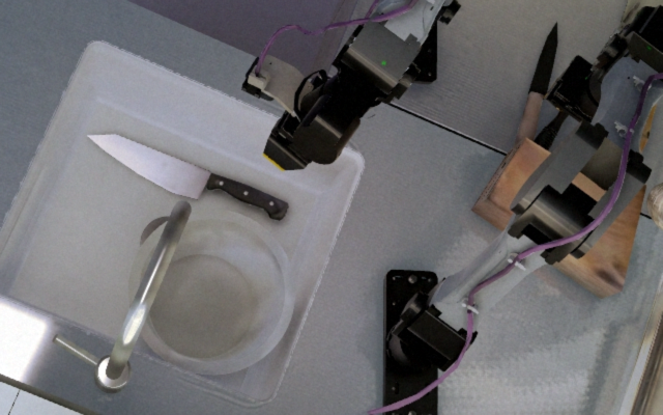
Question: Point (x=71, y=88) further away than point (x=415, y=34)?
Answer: yes

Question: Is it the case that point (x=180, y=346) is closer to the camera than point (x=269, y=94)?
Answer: no

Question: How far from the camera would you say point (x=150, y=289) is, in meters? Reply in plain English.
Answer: Its depth is about 1.36 meters.

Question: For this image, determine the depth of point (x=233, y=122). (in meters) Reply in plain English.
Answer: It's roughly 1.82 meters from the lens.

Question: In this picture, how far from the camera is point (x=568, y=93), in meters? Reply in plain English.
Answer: Depth: 1.70 meters.

